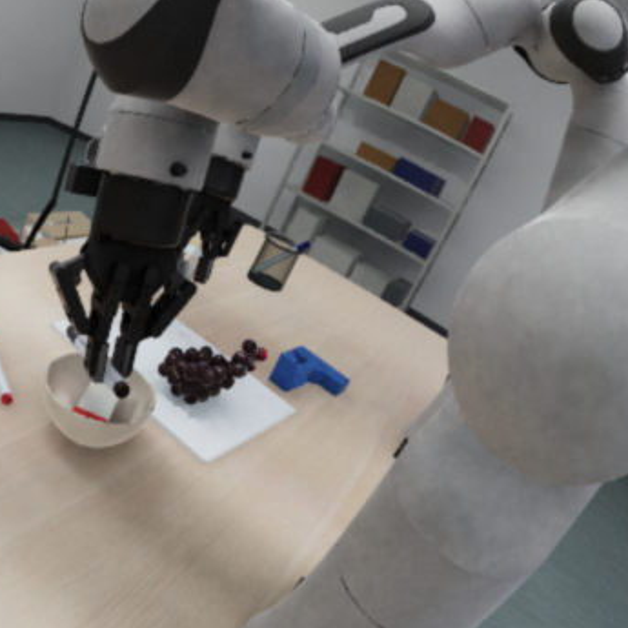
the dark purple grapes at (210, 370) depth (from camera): 0.606 m.
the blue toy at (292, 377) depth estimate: 0.776 m.
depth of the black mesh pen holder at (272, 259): 1.112 m.
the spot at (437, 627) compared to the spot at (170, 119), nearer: The spot at (437, 627).
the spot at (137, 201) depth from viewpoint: 0.380 m.
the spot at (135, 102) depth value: 0.362 m.
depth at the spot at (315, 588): 0.317 m.
